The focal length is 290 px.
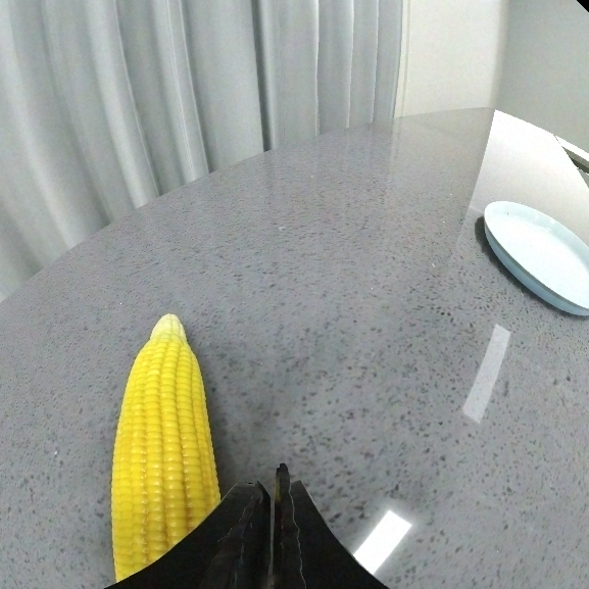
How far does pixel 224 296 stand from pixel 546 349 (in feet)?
0.780

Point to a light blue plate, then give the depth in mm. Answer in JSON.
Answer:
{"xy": [569, 279], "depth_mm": 199}

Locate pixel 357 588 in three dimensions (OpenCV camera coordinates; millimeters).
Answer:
(7, 29, 18)

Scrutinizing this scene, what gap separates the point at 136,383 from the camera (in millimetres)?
106

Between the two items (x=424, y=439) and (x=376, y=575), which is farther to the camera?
(x=424, y=439)

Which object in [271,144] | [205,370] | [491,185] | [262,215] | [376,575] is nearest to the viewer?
[376,575]

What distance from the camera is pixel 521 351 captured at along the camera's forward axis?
15.3 cm

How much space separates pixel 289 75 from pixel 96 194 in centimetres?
36.1

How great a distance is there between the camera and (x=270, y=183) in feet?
1.054

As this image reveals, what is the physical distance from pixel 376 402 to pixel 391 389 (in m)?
0.012

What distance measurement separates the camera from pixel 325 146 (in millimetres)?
423

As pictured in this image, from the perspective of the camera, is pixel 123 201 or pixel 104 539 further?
pixel 123 201

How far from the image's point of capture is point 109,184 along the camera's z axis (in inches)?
11.71

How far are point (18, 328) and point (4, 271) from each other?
0.391 feet

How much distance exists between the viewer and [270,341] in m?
0.168

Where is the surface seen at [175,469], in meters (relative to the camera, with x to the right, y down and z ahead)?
(-0.041, 0.060, 0.081)

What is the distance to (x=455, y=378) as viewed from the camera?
14.5 centimetres

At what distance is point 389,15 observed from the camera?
1.426 ft
